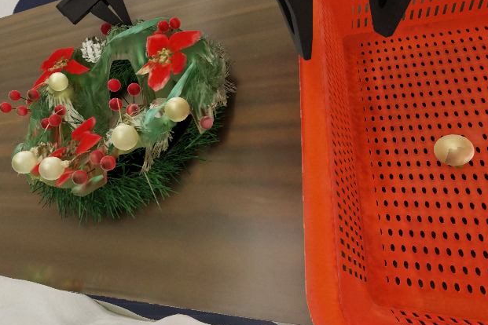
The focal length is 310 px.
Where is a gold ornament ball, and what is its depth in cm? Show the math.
Position in the image: (180, 111)
Opposite edges: (168, 100), (185, 118)
Size in the image = √((185 - 168)² + (118 - 100)²) = 25 px
Physical size ≈ 2.3 cm
Distance = focal length × physical size / size in the image = 310 × 2.3 / 25 = 28.5 cm
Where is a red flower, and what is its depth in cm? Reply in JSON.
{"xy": [163, 70], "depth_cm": 33.3}
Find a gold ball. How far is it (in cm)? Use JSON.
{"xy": [122, 135], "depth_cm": 27.1}
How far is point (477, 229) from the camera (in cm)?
22.0
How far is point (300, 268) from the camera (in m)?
0.256
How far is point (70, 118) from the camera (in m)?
0.380
